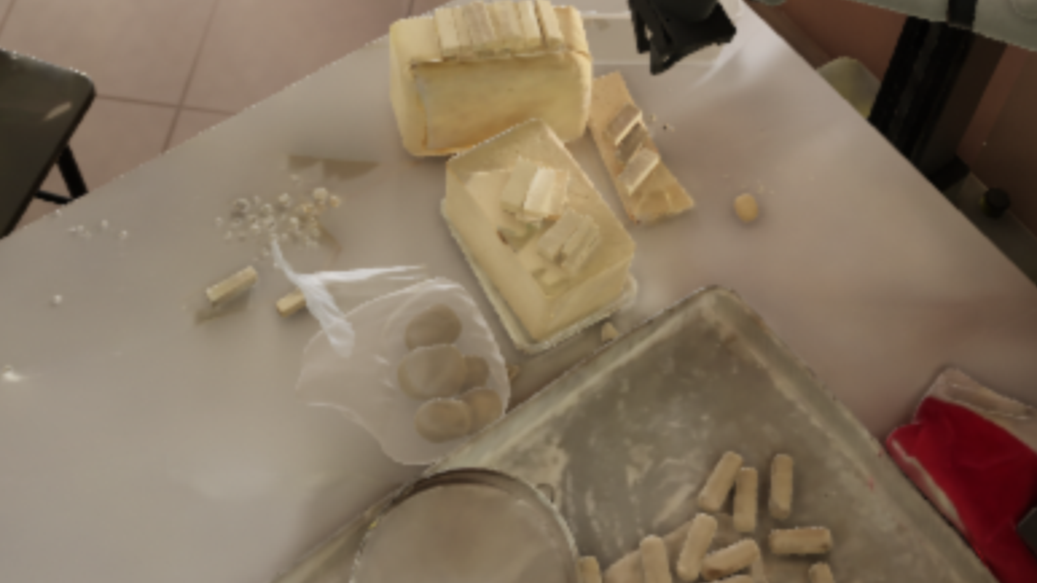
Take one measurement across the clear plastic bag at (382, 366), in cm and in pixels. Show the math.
Real size ≈ 15.7 cm
Edges: (371, 432), (400, 266)
Apparent size = √((400 - 371)² + (432 - 266)²) = 169 px
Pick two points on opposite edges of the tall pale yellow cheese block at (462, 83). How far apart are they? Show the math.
Real size ≈ 20.1 cm
Edges: (390, 89), (590, 73)
Apparent size = √((590 - 390)² + (89 - 73)²) = 201 px
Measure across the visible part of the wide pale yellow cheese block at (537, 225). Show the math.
Real size ≈ 19.2 cm
Edges: (480, 145), (598, 311)
Apparent size = √((598 - 480)² + (311 - 145)²) = 204 px
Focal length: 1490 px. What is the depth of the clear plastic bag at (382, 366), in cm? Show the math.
Distance from the camera = focal length · real size / apparent size = 1490 · 15.7 / 169 = 138.4 cm
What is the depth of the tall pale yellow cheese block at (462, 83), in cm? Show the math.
Distance from the camera = focal length · real size / apparent size = 1490 · 20.1 / 201 = 149.0 cm
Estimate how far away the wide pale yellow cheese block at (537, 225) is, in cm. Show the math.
Distance from the camera = focal length · real size / apparent size = 1490 · 19.2 / 204 = 140.2 cm
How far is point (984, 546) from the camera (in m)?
1.300
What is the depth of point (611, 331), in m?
1.402
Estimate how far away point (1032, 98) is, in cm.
219.1
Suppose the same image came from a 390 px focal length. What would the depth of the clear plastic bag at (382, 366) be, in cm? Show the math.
Distance from the camera = focal length · real size / apparent size = 390 · 15.7 / 169 = 36.2 cm
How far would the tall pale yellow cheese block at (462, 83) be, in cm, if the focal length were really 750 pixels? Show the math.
Distance from the camera = focal length · real size / apparent size = 750 · 20.1 / 201 = 75.0 cm
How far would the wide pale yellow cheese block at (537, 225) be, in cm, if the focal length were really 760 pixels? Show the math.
Distance from the camera = focal length · real size / apparent size = 760 · 19.2 / 204 = 71.5 cm
